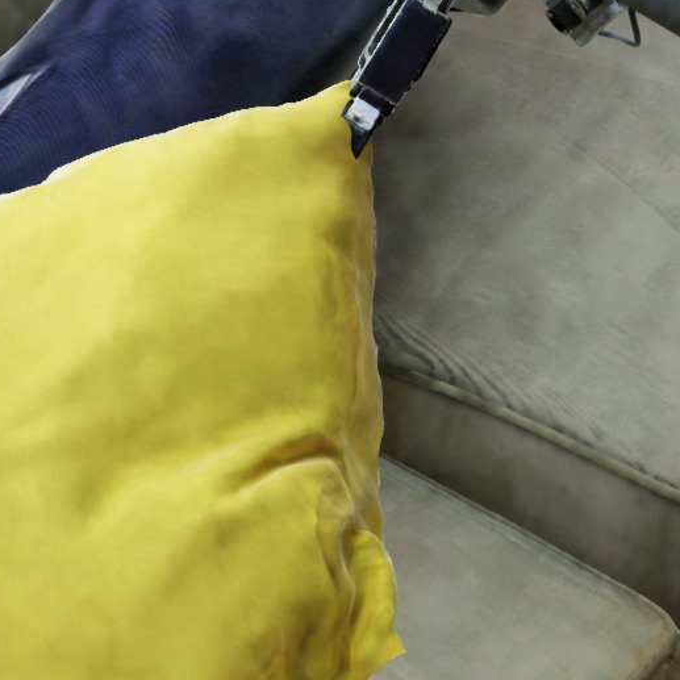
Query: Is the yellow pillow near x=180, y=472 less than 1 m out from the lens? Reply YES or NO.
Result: NO.
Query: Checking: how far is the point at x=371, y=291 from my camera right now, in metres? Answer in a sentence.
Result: Seen from the camera, the point at x=371, y=291 lies at a depth of 2.20 m.
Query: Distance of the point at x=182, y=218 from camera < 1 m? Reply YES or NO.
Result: NO.
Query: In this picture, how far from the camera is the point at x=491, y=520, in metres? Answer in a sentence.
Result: From the viewpoint of this photo, the point at x=491, y=520 is 2.45 m away.
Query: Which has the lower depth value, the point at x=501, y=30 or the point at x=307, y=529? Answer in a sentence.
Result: The point at x=501, y=30 and the point at x=307, y=529 differ in depth, and the closer of them is the point at x=307, y=529.
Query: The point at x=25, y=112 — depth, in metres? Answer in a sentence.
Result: Seen from the camera, the point at x=25, y=112 lies at a depth of 2.37 m.
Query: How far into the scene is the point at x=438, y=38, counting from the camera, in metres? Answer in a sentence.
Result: In camera coordinates, the point at x=438, y=38 has a depth of 2.17 m.
